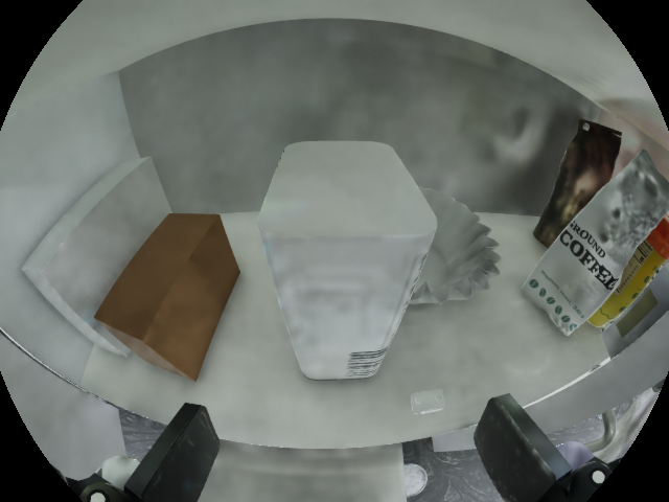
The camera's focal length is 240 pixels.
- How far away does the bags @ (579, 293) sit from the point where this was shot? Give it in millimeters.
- About 155 mm from the camera.
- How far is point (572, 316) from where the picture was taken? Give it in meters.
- 0.167 m from the camera.
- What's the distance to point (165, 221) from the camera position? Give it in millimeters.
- Estimated at 200 mm.
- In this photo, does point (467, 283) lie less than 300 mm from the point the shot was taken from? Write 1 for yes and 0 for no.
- 1
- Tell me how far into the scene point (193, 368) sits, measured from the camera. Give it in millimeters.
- 165 mm from the camera.
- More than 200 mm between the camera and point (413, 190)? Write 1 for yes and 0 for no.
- 0
